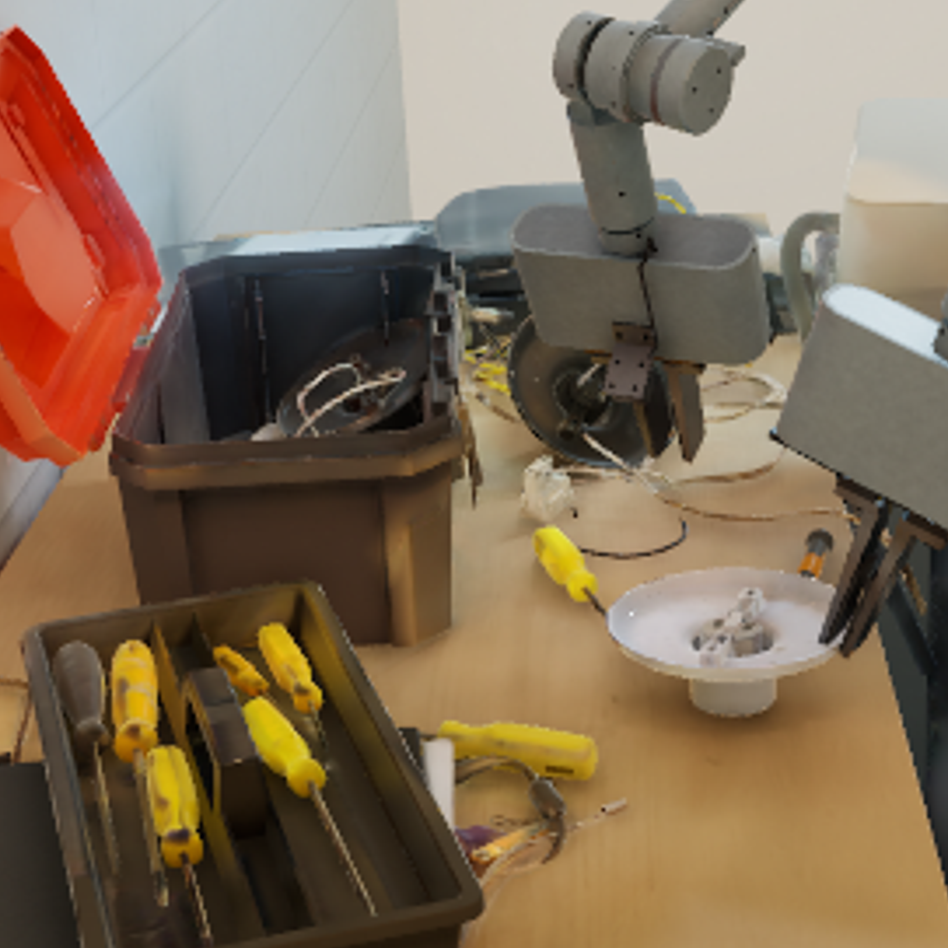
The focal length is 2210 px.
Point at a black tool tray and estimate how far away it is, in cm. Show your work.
Location: (250, 841)
Edge pixels: (59, 830), (412, 759)
Apparent size = sqrt((412 - 59)^2 + (830 - 759)^2) = 360 px
True size: about 17.2 cm
Distance from the camera = focal length * true size / apparent size = 2210 * 17.2 / 360 = 105.6 cm
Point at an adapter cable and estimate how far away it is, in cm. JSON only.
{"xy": [550, 809], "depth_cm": 114.9}
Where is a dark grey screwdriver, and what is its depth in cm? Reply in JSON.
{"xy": [82, 687], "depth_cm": 120.3}
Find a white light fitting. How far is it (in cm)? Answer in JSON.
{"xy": [771, 624], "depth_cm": 128.0}
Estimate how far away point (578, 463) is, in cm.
161.3
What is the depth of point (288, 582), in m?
1.293
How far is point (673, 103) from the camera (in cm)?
121.0
